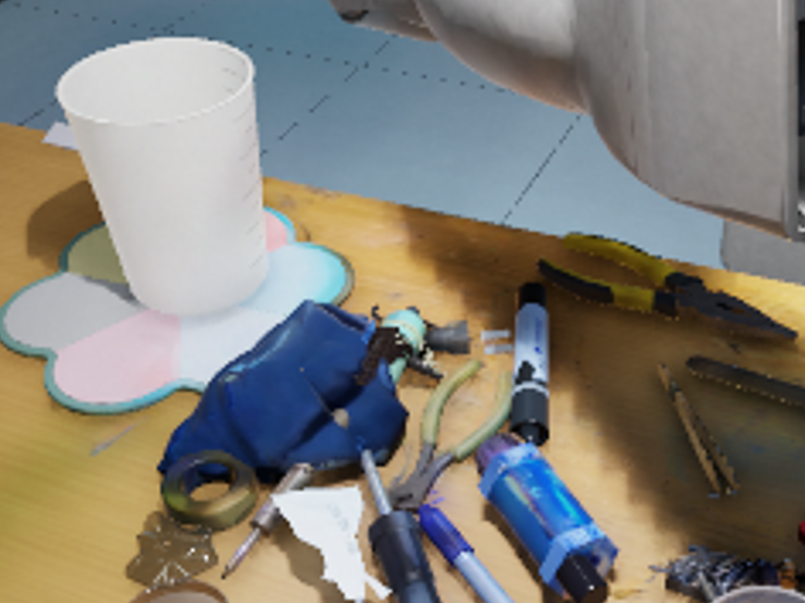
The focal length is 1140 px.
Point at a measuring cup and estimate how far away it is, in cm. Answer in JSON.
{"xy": [165, 155], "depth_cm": 60.2}
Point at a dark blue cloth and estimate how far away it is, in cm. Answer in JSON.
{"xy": [267, 390], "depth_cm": 58.8}
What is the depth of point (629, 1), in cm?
38.5
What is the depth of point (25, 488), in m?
0.578
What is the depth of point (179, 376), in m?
0.636
